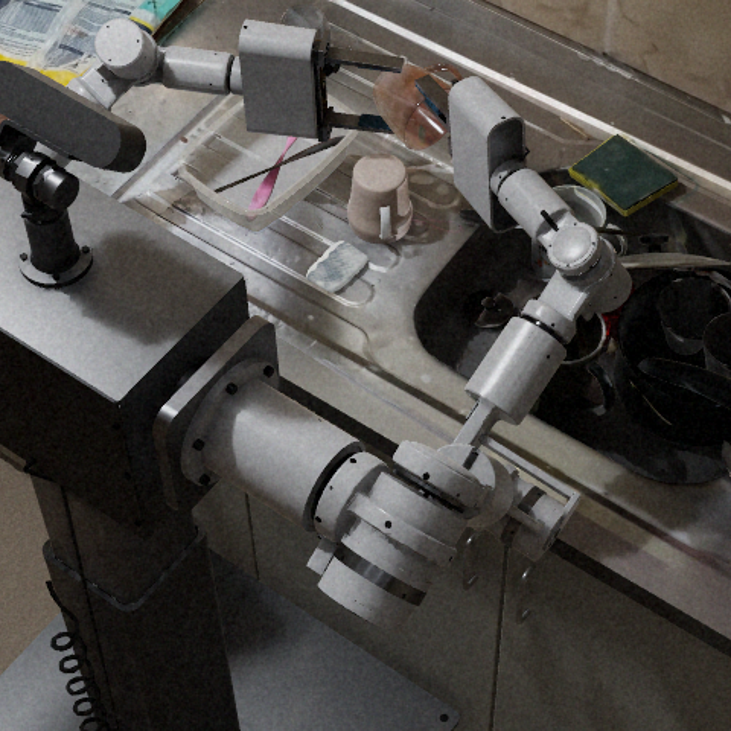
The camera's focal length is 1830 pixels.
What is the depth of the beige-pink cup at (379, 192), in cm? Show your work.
Actual size ~ 11.3 cm
Opposite edges: (379, 154), (379, 243)
Apparent size = 243 - 154 = 89 px
Distance = focal length * actual size / apparent size = 1830 * 11.3 / 89 = 232.3 cm
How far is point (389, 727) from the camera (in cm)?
256.2
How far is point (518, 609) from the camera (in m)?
2.22
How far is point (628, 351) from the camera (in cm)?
232.4
